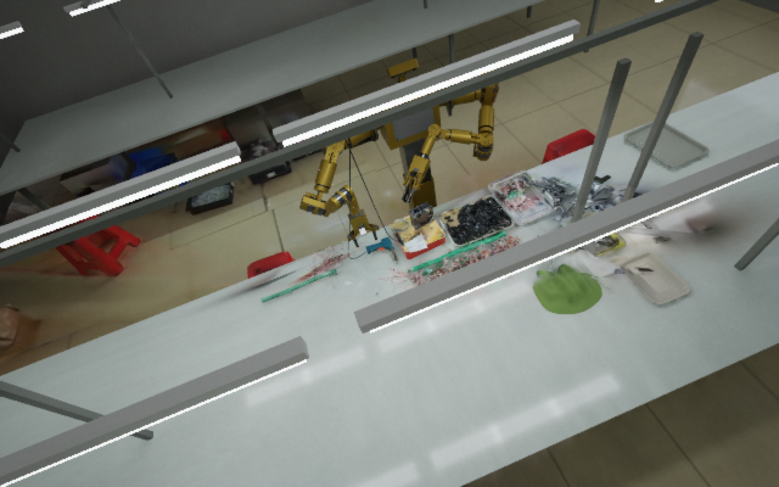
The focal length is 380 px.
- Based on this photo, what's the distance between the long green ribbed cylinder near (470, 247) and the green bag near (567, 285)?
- Close to 0.49 meters.
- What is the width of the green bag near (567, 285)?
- I'd put it at 0.29 meters.
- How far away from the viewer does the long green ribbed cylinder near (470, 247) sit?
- Its depth is about 1.99 meters.
